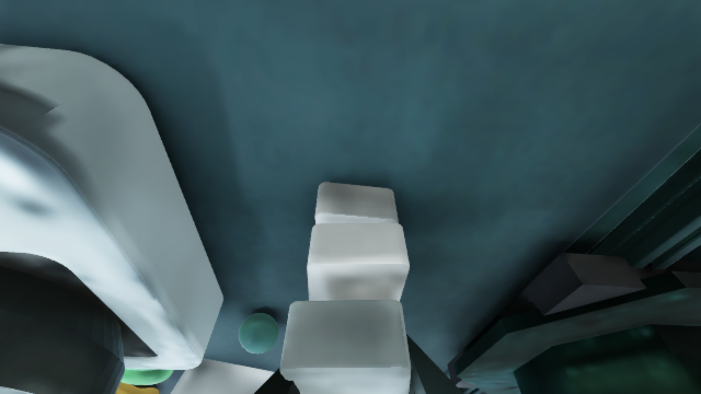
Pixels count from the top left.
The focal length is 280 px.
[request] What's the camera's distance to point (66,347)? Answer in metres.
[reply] 0.105 metres
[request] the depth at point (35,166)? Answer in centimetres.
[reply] 7.4 centimetres
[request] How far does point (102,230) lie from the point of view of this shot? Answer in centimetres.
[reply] 9.2 centimetres
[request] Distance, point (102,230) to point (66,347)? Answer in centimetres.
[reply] 5.4 centimetres
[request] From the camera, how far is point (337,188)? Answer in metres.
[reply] 0.133 metres
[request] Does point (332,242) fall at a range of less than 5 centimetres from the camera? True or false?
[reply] False
